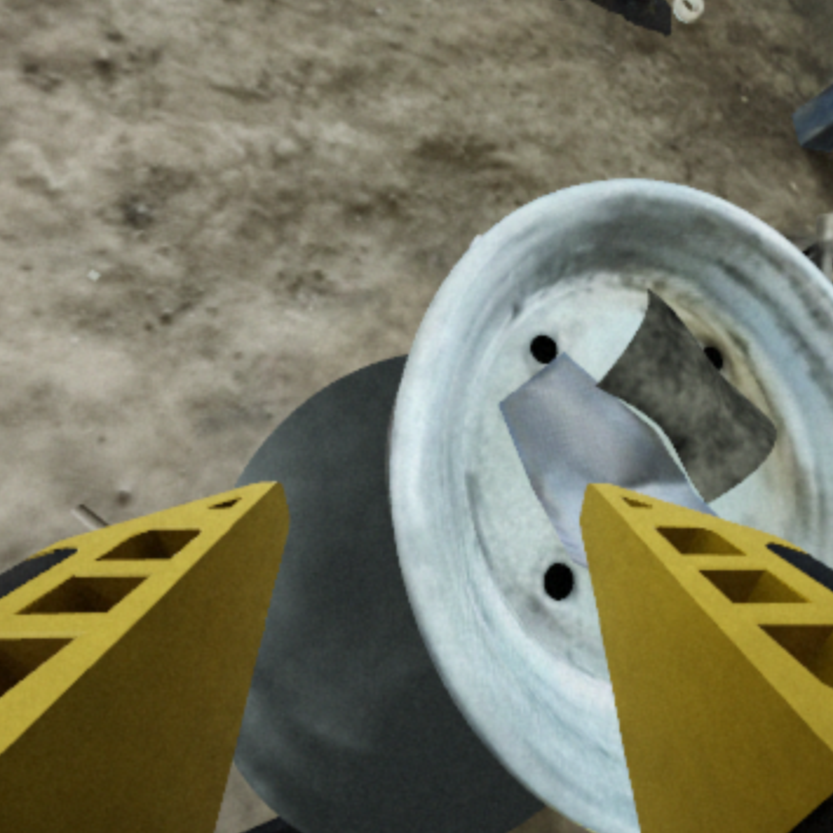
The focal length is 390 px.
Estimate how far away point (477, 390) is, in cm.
13.9
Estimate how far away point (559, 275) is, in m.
0.147
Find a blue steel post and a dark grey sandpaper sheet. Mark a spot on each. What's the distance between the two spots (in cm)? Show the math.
Blue steel post: pixel (822, 125), depth ≈ 68.7 cm
Dark grey sandpaper sheet: pixel (730, 444), depth ≈ 15.0 cm
Difference across the image ≈ 70.8 cm
Depth difference = 68.7 − 15.0 = 53.7 cm
Straight-line distance = √(difference across the image² + depth difference²) = √(70.8² + 53.7²) = 88.9 cm
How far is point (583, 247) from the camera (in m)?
0.146
